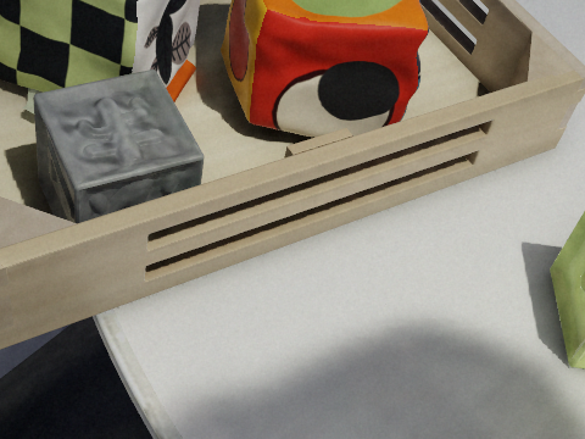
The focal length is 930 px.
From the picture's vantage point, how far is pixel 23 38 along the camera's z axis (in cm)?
41.8

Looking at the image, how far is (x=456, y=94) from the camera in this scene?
501 millimetres

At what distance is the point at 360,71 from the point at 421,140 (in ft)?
0.143

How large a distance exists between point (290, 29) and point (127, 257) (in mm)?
122

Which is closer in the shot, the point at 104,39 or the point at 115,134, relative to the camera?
the point at 115,134

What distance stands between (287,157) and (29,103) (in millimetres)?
140

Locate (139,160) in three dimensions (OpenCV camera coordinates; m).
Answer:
(-0.060, -0.023, 0.363)

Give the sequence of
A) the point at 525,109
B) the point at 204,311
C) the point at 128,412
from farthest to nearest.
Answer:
the point at 128,412 > the point at 525,109 > the point at 204,311

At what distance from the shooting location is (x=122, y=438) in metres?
1.492

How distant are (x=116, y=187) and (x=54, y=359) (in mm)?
1274

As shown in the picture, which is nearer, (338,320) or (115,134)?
(115,134)

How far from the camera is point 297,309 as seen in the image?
1.303ft

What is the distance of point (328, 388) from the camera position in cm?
37.4

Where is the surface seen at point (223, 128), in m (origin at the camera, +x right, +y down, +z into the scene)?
(-0.034, -0.045, 0.455)

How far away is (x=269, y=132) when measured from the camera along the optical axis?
1.506 feet

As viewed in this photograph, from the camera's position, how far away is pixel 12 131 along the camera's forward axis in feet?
1.416

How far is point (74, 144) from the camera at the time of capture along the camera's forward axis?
36.4cm

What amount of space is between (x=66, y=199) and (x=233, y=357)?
94mm

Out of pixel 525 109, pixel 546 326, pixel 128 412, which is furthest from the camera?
pixel 128 412

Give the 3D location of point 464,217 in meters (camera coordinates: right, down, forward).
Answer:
(0.083, -0.001, 0.448)

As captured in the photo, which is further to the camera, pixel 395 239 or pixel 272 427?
pixel 395 239

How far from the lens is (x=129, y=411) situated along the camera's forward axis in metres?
1.525

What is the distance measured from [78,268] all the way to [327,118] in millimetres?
150
